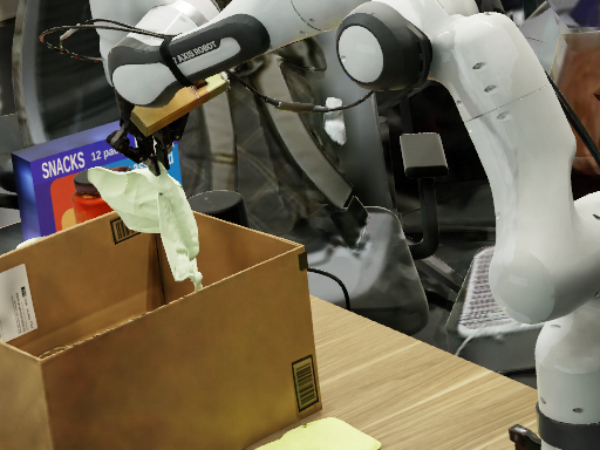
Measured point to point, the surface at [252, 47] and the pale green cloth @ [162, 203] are 1.5 feet apart.
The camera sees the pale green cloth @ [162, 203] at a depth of 10.1 feet.
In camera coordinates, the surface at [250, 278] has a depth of 10.0 feet.
